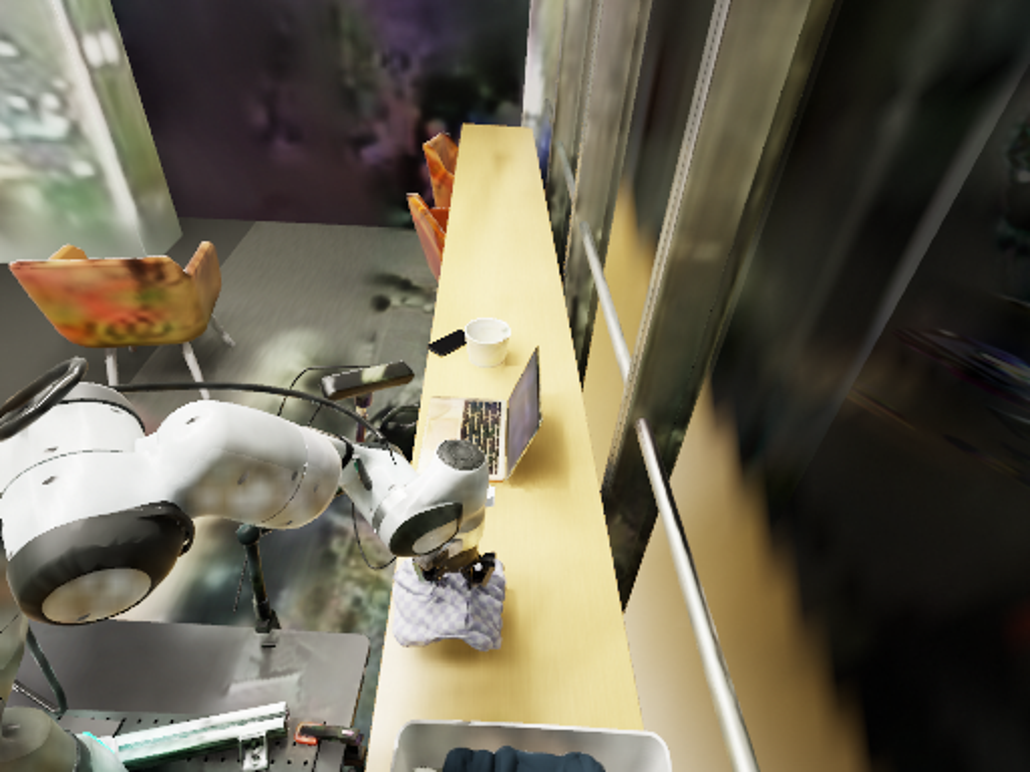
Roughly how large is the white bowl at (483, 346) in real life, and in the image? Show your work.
Actual span ≈ 12.4 cm
Edges: (466, 342), (508, 342)
Span in pixels = 508 - 466 = 42 px
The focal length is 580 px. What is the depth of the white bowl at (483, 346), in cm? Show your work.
Distance from the camera = focal length * actual span / span in pixels = 580 * 12.4 / 42 = 171.2 cm
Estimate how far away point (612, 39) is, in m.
1.837
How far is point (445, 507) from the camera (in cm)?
78.7
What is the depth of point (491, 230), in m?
2.535
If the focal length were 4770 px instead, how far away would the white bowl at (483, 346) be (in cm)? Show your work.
Distance from the camera = focal length * actual span / span in pixels = 4770 * 12.4 / 42 = 1408.3 cm
